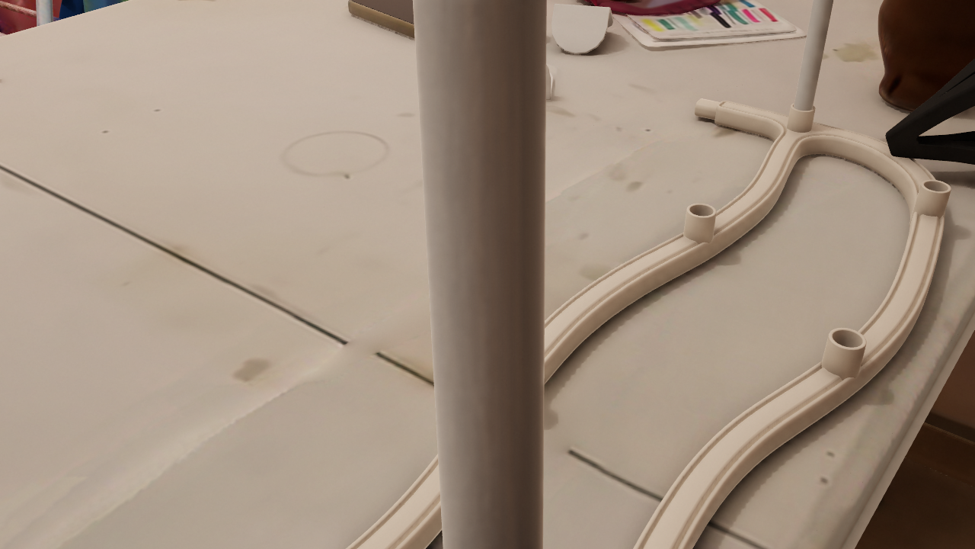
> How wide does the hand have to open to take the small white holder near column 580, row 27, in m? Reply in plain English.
The width across the small white holder near column 580, row 27 works out to 0.042 m.
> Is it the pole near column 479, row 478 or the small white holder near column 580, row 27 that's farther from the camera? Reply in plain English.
Depth comparison of the pole near column 479, row 478 and the small white holder near column 580, row 27: the farther is the small white holder.
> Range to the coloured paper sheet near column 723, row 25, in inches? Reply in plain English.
From the lens, the coloured paper sheet near column 723, row 25 is about 29.1 in away.
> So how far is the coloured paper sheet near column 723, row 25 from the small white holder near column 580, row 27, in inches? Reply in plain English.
A straight line from the coloured paper sheet near column 723, row 25 to the small white holder near column 580, row 27 would be 5.0 in long.
